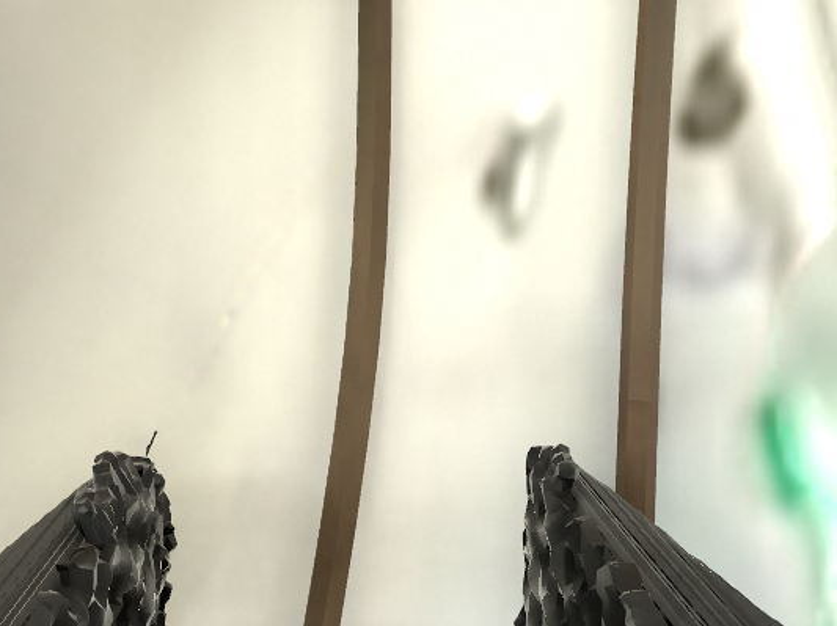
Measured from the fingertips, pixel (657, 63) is 7.0 cm away.
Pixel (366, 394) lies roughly 2.5 cm from the fingertips.
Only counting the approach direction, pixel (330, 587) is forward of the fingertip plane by 0.9 cm.
